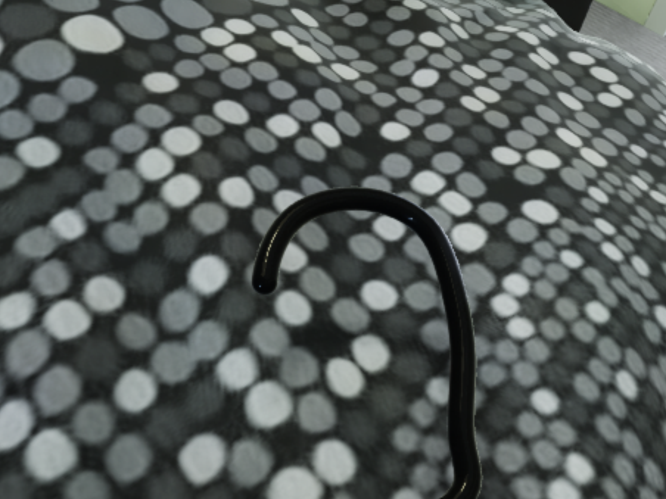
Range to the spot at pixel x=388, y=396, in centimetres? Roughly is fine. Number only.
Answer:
21
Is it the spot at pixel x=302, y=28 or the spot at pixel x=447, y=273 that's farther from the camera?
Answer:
spot at pixel x=302, y=28
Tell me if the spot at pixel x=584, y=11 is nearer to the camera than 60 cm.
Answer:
no
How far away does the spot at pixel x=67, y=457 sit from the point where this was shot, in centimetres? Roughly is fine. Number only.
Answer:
18
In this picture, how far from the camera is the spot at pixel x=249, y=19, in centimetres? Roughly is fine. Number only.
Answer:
32
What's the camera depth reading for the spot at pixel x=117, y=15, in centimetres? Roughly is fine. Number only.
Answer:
29
